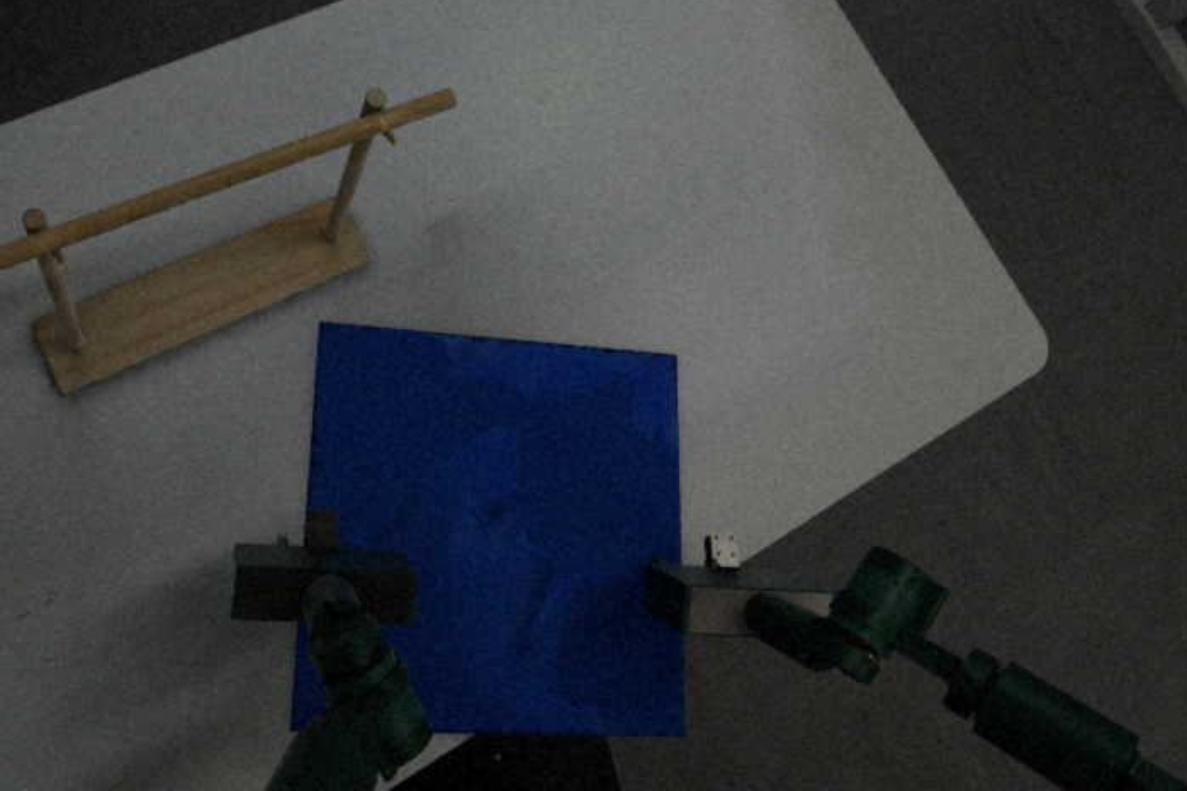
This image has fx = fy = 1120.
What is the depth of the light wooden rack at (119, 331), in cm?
109.3
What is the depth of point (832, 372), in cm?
129.1
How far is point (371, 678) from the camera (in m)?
0.758
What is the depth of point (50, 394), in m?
1.082
